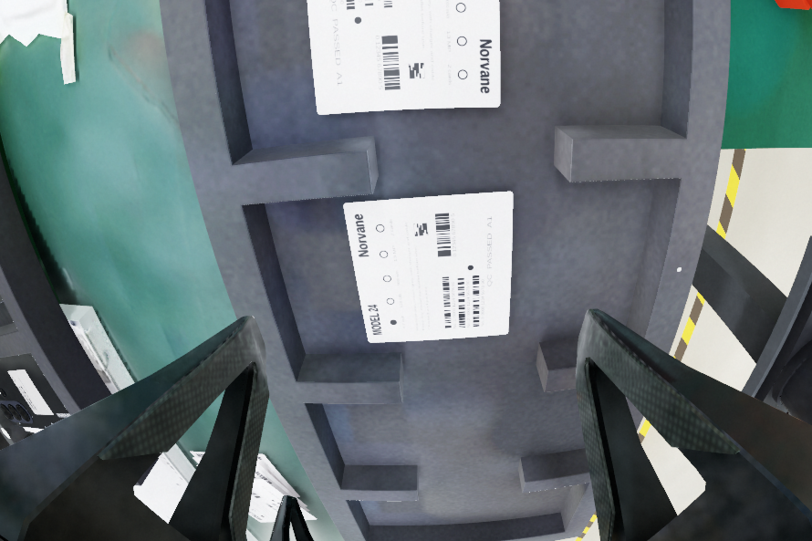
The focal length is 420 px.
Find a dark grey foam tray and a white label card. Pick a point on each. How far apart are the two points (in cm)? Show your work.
Dark grey foam tray: at (473, 414), depth ≈ 23.9 cm
White label card: at (408, 270), depth ≈ 19.0 cm
Gap in the image plane ≈ 10.3 cm
Depth gap = 23.9 - 19.0 = 4.9 cm
Straight-line distance = √(gap in the image plane² + depth gap²) = √(10.3² + 4.9²) = 11.4 cm
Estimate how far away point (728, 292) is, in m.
0.296
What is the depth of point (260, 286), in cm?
17.2
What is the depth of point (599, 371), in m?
0.091
